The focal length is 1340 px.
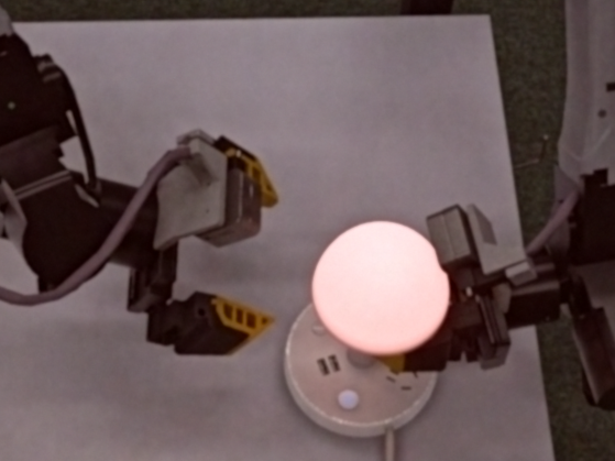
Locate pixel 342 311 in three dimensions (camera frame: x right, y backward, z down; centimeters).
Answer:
(2.3, -86.3, 5.2)

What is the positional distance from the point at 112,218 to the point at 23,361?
173mm

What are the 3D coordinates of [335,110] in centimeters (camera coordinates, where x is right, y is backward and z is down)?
(2.4, -113.8, -10.1)

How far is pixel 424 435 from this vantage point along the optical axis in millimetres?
1005

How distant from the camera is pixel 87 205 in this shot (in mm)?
833

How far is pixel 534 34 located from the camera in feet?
6.396

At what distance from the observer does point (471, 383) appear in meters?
1.026

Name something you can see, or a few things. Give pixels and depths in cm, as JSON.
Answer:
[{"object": "table lamp", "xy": [352, 394], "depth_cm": 98.5}]

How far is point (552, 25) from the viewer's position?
1958mm

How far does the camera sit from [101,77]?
3.756 ft

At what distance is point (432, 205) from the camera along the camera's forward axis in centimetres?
109.8

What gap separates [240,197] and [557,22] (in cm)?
118.8

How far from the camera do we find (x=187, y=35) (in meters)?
1.168
